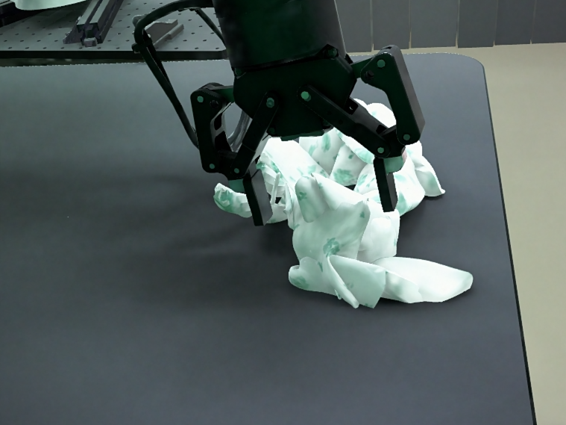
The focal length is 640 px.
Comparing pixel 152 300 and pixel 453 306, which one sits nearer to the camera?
pixel 453 306

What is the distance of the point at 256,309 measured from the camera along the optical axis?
17.08 inches

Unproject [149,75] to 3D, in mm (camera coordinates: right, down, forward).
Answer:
(-169, -173, 817)

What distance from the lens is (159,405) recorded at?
1.229 feet

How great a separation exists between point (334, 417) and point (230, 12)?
240 mm

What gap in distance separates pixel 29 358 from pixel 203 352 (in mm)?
116

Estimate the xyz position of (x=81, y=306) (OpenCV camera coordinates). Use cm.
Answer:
(-14.3, 6.7, 45.6)

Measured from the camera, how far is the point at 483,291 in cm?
42.4

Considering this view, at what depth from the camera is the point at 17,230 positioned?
0.55 meters

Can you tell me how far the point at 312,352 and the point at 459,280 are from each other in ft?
0.36

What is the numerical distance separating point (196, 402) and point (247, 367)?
3.8 centimetres

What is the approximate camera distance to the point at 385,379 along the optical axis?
1.224 feet

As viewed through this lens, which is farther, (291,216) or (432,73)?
(432,73)

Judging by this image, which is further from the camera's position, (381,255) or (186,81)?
(186,81)

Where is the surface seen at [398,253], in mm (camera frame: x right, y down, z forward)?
(84, 30, 467)

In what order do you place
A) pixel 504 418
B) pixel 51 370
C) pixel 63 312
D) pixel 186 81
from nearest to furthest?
pixel 504 418 → pixel 51 370 → pixel 63 312 → pixel 186 81

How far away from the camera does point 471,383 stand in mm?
364

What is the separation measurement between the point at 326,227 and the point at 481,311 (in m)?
0.12

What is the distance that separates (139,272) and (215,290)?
0.217 ft

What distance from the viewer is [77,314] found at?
1.476 feet

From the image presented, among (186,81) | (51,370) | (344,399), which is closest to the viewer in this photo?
(344,399)

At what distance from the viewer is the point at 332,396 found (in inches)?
14.43

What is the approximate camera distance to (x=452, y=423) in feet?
1.13
